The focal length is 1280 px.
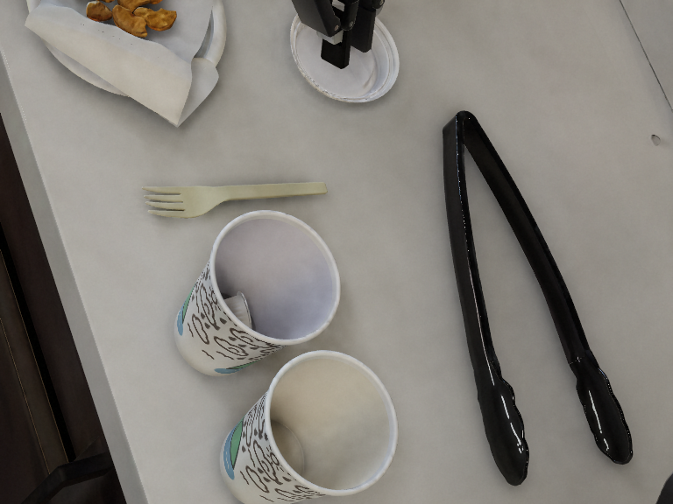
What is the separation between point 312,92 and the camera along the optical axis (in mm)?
1006

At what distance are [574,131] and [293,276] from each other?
1.218 ft

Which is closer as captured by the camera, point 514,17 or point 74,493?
point 74,493

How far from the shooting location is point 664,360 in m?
1.053

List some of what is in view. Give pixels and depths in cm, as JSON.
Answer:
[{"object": "pretzel", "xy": [159, 24], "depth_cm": 94.4}, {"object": "beige fork", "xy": [192, 201], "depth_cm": 92.0}, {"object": "paper cup", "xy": [305, 407], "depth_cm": 85.0}]

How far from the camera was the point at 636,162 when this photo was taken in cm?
112.8

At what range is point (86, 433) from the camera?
1.020 m

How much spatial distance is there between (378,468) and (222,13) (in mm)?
391

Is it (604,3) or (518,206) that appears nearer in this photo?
(518,206)

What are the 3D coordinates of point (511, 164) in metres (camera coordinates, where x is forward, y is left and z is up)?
(1.065, -0.146, 0.073)

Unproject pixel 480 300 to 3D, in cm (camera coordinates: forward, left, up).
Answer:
(96.3, -10.9, -3.7)

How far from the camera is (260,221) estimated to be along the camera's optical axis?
32.11 inches

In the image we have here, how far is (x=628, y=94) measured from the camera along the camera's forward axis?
3.796 feet

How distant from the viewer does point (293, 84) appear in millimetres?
1002

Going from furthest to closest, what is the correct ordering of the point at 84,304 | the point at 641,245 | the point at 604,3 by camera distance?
the point at 604,3, the point at 641,245, the point at 84,304

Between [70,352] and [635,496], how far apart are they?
1.492 feet

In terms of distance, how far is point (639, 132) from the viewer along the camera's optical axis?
3.753 feet

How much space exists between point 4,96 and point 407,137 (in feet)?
1.037
